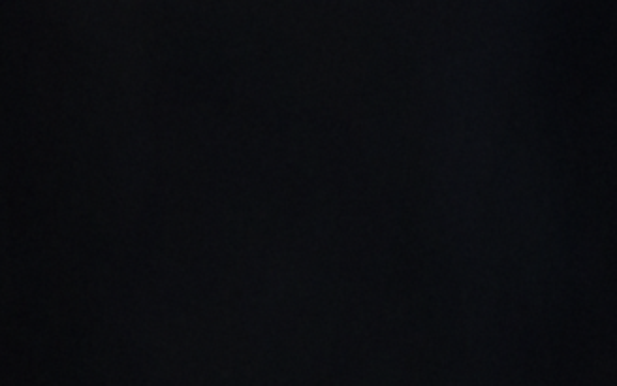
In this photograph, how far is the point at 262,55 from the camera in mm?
101

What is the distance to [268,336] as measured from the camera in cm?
10.0

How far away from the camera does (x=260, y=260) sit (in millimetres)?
101

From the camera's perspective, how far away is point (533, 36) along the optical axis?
10.8cm

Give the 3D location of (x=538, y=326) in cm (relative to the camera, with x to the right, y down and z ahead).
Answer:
(1.6, 0.9, 10.6)

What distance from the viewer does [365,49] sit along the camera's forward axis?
0.338 feet

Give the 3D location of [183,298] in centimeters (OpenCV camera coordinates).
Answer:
(-0.8, 0.7, 10.0)

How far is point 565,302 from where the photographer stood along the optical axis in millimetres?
107

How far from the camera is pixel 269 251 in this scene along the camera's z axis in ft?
0.33

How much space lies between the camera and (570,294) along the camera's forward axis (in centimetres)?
10.8

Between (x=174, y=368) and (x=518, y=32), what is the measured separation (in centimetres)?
3.3

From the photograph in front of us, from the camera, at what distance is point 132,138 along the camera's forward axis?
10.0 cm

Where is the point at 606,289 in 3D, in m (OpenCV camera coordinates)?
(0.021, 0.007, 0.109)
